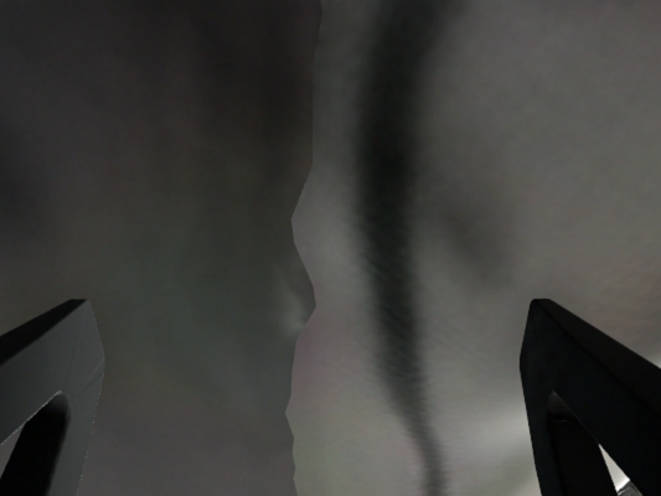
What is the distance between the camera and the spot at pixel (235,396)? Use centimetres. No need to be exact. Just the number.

14

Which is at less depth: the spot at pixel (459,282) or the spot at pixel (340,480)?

spot at pixel (459,282)

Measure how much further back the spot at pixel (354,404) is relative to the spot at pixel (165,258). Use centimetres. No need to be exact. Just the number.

5

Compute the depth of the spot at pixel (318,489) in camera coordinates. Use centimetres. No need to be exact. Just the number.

21

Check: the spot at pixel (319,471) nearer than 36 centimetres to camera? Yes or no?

yes

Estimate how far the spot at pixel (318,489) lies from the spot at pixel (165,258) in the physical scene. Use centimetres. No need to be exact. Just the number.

12

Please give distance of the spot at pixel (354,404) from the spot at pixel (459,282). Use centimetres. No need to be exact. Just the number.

6

